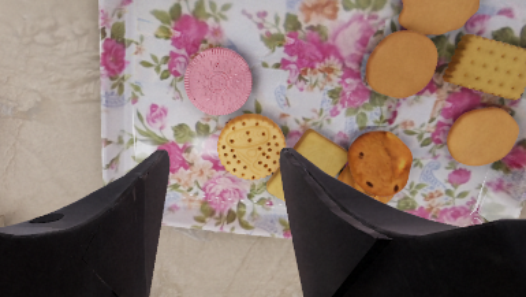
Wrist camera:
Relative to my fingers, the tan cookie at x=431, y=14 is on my right.
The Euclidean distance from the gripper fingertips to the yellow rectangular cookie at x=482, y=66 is 17.8 cm.
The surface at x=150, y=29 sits 10.6 cm from the gripper's fingertips.
